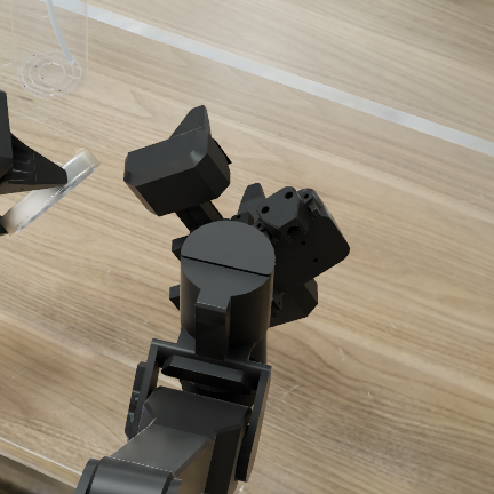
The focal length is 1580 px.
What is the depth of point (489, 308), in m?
1.331
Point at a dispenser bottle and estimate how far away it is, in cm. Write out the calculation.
Location: (56, 46)
Endpoints: (14, 49), (87, 49)
Apparent span = 87 − 14 = 73 px
Physical span ≈ 6.7 cm
Distance = focal length × physical span ÷ apparent span = 1580 × 6.7 ÷ 73 = 145.0 cm
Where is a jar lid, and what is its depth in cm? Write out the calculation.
Location: (80, 164)
Endpoints: (4, 228), (94, 155)
Apparent span = √((94 − 4)² + (228 − 155)²) = 116 px
Physical span ≈ 8.4 cm
Distance = focal length × physical span ÷ apparent span = 1580 × 8.4 ÷ 116 = 114.4 cm
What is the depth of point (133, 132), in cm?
144.5
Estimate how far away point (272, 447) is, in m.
1.239
